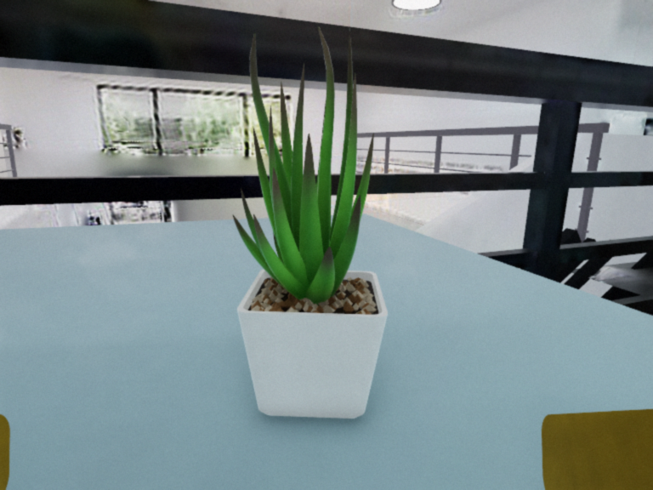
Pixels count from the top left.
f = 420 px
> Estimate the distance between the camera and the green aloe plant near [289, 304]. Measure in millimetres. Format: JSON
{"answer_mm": 150}
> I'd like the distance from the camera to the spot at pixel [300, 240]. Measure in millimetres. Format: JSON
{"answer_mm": 142}
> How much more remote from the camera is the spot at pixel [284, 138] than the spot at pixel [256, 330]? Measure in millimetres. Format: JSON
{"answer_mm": 29}
